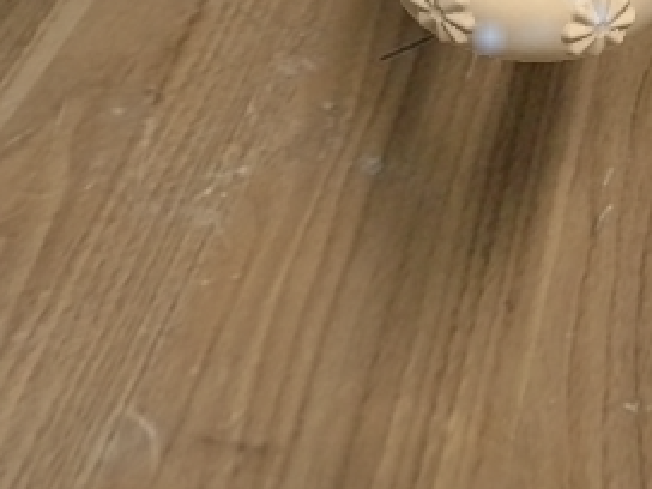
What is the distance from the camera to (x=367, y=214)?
302 millimetres

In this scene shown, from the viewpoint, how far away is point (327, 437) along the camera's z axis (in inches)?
9.94

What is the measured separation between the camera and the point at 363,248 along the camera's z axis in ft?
0.963

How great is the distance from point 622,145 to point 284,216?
10.6 centimetres

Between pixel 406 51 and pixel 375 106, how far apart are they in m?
0.029

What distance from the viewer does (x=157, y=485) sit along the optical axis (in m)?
0.249

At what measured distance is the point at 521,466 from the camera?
0.791ft

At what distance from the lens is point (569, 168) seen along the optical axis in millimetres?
308

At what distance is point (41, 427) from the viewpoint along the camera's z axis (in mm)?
263

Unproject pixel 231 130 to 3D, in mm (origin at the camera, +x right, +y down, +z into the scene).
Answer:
(-28, -35, 331)

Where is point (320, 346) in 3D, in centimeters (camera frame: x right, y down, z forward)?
(-0.1, 2.7, 27.2)

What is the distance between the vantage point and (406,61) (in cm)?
34.8

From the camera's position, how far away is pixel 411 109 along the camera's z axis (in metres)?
0.332

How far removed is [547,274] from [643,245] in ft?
0.099

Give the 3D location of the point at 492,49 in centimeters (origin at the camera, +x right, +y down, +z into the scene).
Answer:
(2.7, -3.1, 16.6)
